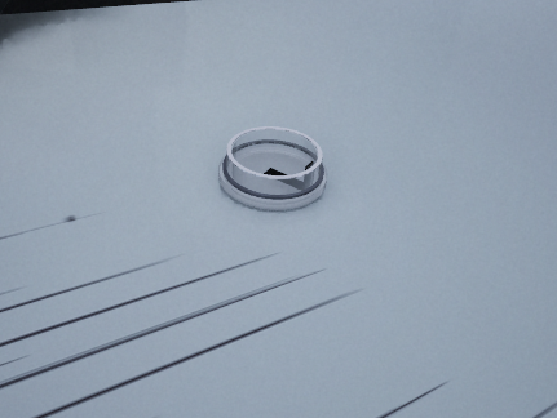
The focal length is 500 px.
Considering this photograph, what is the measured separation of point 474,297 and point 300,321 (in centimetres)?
4.0

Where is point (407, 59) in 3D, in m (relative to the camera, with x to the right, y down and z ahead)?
(0.056, -0.065, 0.216)

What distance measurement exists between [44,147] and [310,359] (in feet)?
0.32

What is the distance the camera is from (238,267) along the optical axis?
4.40 inches

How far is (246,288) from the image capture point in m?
0.11

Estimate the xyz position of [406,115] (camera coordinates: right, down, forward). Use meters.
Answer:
(0.045, -0.033, 0.175)

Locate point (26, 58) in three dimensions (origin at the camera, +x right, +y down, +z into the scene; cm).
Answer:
(-9.3, -5.6, 18.7)

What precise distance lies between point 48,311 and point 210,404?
0.04 m

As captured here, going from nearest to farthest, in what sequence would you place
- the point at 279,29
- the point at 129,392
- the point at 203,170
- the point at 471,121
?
the point at 129,392 < the point at 203,170 < the point at 471,121 < the point at 279,29

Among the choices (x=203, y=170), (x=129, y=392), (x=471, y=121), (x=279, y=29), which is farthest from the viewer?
(x=279, y=29)

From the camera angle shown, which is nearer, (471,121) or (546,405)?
(546,405)

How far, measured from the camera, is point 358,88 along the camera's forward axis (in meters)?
0.19

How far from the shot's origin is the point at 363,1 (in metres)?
0.28

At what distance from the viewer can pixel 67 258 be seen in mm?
110

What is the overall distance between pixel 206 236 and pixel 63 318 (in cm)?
3.5

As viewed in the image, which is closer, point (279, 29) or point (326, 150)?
point (326, 150)

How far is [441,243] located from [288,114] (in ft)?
0.23

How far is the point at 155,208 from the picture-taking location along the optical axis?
12.6 cm

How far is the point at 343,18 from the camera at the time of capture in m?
0.25

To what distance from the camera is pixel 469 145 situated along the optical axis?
16.2 cm

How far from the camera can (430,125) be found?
0.558 feet

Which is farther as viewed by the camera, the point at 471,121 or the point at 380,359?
the point at 471,121

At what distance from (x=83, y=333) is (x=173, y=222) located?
0.04m
